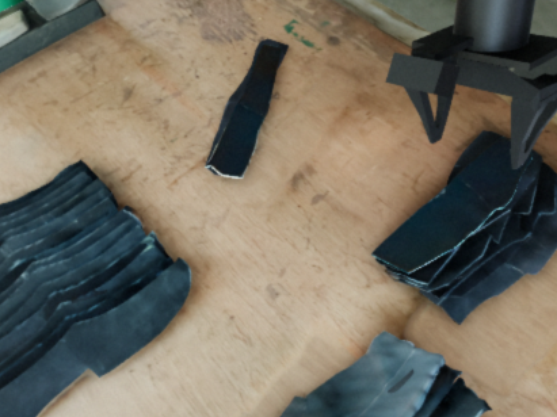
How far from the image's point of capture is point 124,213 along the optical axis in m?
0.541

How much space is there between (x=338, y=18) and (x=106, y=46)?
0.295 meters

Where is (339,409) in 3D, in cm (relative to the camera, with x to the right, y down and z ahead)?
(4.9, 16.3, 44.5)

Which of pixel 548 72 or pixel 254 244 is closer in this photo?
pixel 254 244

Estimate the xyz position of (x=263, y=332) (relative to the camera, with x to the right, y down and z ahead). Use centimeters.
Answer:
(-1.4, 11.3, 49.5)

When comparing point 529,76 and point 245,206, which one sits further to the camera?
point 529,76

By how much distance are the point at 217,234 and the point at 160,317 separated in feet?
0.336

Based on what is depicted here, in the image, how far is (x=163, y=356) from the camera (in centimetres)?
48.2

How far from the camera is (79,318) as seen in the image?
48.5cm

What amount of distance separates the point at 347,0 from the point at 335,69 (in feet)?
0.480

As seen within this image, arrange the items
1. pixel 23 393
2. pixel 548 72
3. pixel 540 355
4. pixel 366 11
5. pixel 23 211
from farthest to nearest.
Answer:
pixel 548 72 → pixel 366 11 → pixel 23 211 → pixel 540 355 → pixel 23 393

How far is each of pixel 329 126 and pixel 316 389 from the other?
29.0 centimetres

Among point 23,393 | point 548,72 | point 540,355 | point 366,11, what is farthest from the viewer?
point 548,72

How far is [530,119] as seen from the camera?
427 mm

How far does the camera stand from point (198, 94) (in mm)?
642

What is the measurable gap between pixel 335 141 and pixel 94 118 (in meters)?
0.275

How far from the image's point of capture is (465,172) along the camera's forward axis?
1.864 feet

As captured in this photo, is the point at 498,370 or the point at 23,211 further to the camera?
the point at 23,211

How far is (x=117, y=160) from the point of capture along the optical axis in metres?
0.591

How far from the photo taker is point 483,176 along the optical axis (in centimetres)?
55.9

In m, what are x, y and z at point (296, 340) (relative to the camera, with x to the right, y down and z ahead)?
(0.016, 0.119, 0.492)

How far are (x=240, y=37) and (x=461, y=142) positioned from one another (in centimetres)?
29.7

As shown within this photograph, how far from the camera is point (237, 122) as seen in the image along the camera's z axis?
0.613 m
